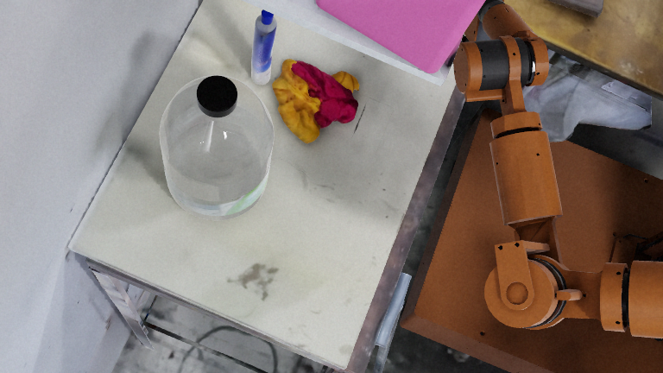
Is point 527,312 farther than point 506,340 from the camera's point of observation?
No

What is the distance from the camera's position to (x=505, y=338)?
175.2 centimetres

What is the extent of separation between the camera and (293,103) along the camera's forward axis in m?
1.244

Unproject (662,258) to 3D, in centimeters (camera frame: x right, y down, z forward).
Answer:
(73.0, 15.9, 168.2)

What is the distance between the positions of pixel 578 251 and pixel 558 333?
0.212 m

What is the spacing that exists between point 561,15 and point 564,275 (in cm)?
69.0

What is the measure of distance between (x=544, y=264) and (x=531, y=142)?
0.170 meters

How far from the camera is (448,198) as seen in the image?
192.5cm

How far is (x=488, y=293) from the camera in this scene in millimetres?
834

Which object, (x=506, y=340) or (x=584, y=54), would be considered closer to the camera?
(x=584, y=54)

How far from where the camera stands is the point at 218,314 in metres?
1.151

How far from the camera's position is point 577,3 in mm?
1381

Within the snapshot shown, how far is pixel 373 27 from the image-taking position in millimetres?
802

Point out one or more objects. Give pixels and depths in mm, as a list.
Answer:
- red cloth [334,98]: 1259 mm
- blue-grey cylindrical bar [396,308]: 1200 mm
- white rectangular board [350,37]: 825 mm
- yellow cloth [293,94]: 1251 mm
- large clear plastic bottle [203,171]: 997 mm

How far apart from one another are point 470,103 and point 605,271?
1.141 metres

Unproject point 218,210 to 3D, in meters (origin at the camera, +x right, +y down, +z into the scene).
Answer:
(-0.165, 0.035, 1.117)

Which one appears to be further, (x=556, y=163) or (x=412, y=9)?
(x=556, y=163)

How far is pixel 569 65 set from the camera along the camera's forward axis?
1.758m
